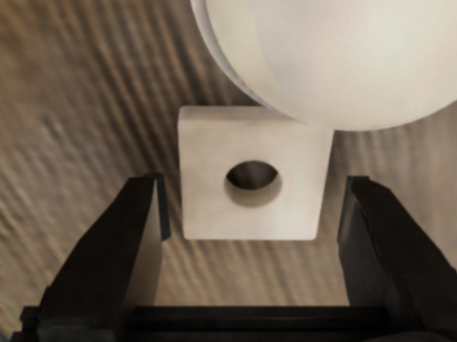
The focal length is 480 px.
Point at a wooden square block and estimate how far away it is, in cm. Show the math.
Position in the image: (213, 195)
Edges: (180, 173), (326, 173)
Size in pixels = 326 - 180 = 146 px
True size ≈ 4.2 cm
Depth = focal length · true size / size in pixels = 480 · 4.2 / 146 = 13.8 cm
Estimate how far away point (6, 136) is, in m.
0.144
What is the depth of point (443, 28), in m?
0.047
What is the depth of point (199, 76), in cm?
13.2
